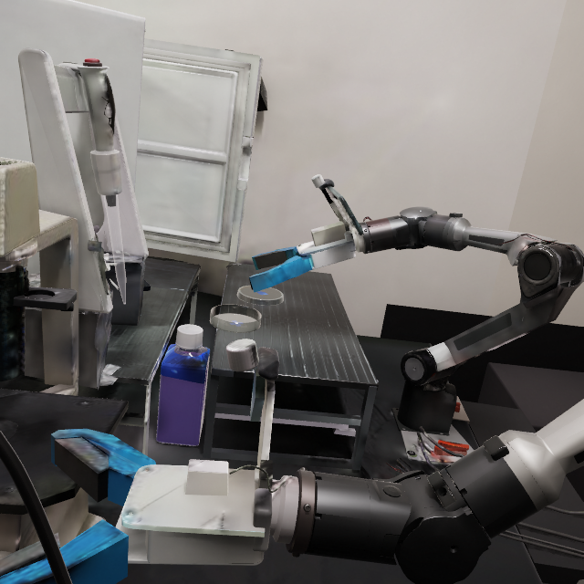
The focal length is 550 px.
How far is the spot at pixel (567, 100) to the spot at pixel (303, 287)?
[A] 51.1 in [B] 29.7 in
B
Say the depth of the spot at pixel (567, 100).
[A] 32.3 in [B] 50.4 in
B
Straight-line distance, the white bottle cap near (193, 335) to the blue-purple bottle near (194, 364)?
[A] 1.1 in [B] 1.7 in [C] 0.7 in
B
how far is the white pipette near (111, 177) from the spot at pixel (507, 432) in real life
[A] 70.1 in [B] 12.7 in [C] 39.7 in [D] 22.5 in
D
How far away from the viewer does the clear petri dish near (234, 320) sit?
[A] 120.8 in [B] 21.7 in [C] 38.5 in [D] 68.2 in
C
